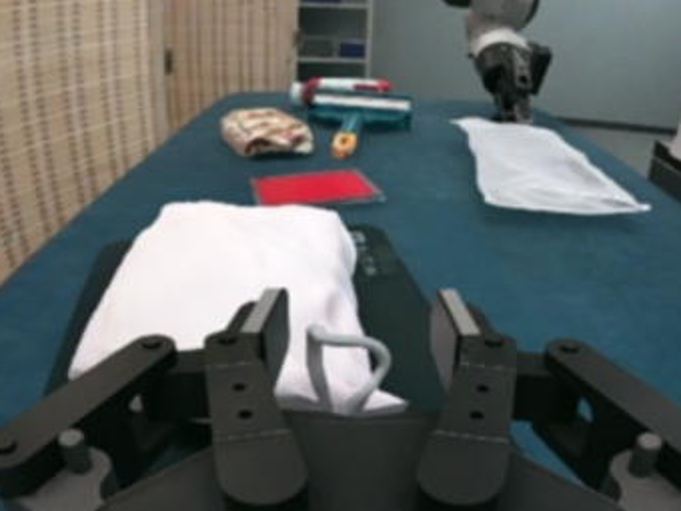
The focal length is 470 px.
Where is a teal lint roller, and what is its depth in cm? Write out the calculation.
Position in the image: (399, 109)
Edge pixels: (308, 121), (410, 127)
Apparent size = sqrt((410 - 308)^2 + (127 - 121)^2) = 102 px
True size: about 16.6 cm
Distance = focal length * true size / apparent size = 470 * 16.6 / 102 = 76.5 cm
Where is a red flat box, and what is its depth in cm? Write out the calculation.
Position in the image: (293, 189)
Edge pixels: (258, 193), (362, 182)
Apparent size = sqrt((362 - 258)^2 + (193 - 182)^2) = 105 px
True size: about 11.2 cm
Distance = focal length * true size / apparent size = 470 * 11.2 / 105 = 50.1 cm
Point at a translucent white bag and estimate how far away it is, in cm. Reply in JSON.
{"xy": [535, 169], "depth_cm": 47.4}
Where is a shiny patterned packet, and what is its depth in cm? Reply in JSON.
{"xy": [287, 135], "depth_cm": 60.2}
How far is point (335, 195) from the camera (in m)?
0.471
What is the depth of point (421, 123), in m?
0.811
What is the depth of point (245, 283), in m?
0.236
